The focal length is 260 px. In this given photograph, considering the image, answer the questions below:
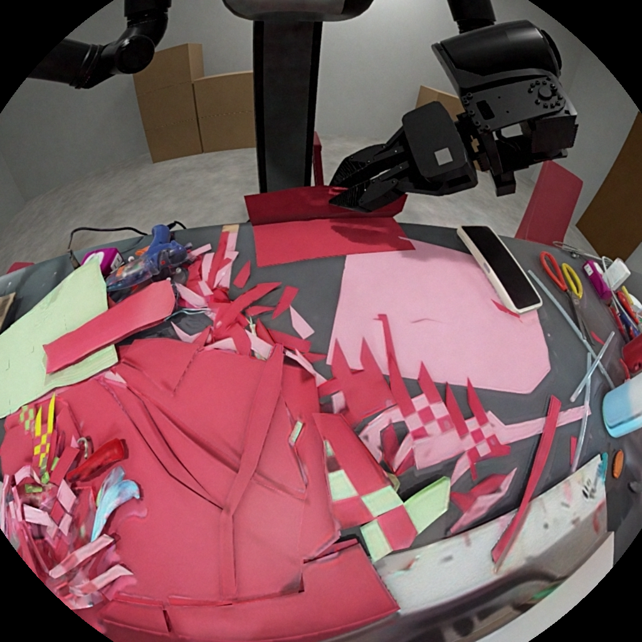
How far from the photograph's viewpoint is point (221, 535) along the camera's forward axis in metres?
0.14

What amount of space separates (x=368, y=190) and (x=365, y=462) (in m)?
0.25

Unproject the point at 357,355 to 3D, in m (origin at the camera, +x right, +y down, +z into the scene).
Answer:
(0.035, 0.033, 0.249)

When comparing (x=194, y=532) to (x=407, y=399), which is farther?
(x=407, y=399)

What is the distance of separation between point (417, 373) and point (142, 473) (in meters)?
0.27

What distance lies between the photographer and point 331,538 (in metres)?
0.15

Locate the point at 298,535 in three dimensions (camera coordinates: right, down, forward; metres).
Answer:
(-0.017, 0.156, 0.147)

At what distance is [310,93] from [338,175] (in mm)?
394

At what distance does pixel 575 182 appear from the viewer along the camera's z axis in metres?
0.65

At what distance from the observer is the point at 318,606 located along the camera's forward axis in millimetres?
111

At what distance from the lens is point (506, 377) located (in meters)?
0.24

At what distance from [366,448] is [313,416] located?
4.8cm

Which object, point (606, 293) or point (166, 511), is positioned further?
point (606, 293)

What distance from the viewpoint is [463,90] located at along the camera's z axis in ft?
0.46

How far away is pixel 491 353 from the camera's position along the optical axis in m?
0.26

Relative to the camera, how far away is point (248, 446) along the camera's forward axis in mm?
183

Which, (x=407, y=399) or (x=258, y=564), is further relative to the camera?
(x=407, y=399)
